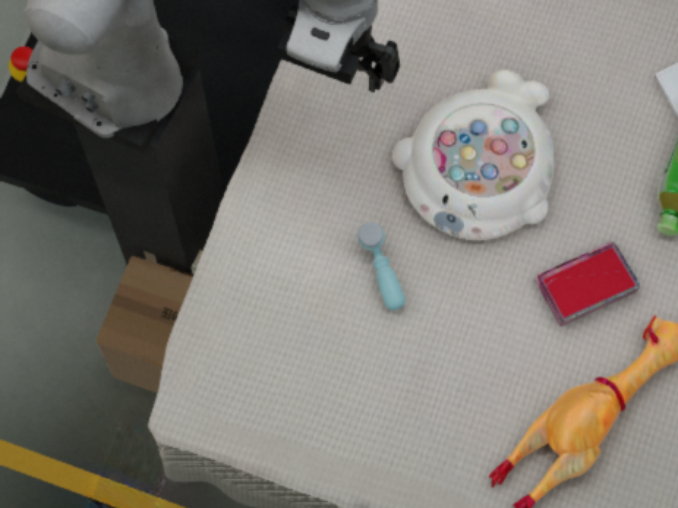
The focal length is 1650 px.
**Tell me how wide the red ink pad case is.**
Something like 0.08 m.

**How long would the red ink pad case be if I held it up to a ruler?**
My estimate is 0.13 m.

**Can you estimate how far the orange rubber chicken at (576, 434) is from the red ink pad case at (573, 287)?**
The distance is about 0.22 m.

**Estimate how far from the lens the blue toy hammer is.**
Estimated at 2.24 m.

**Please report the distance between the lens and the orange rubber chicken.**
I'd say 2.15 m.

